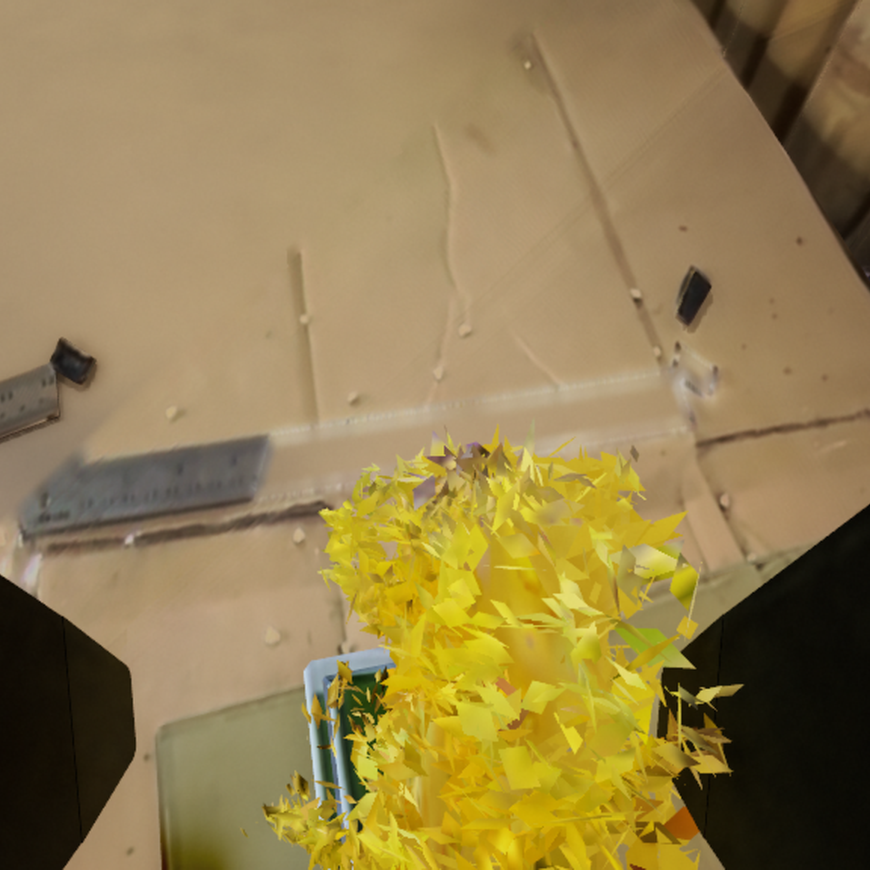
The range from the camera to the small black block at x=697, y=287 is 0.38m.
The range from the camera to the point at x=367, y=769 is 0.09m.
The range from the camera to the point at x=410, y=506 is 0.11m.
For a straight-on approach to the small black block at x=697, y=287, shift the end effector 0.16m right and 0.07m up.
In the wrist camera image, the vertical offset of the point at x=367, y=769 from the gripper's pointing line is 0.02m down.
The sideways and vertical offset from the gripper's axis to the point at x=410, y=506 is 0.00m right and 0.01m up.
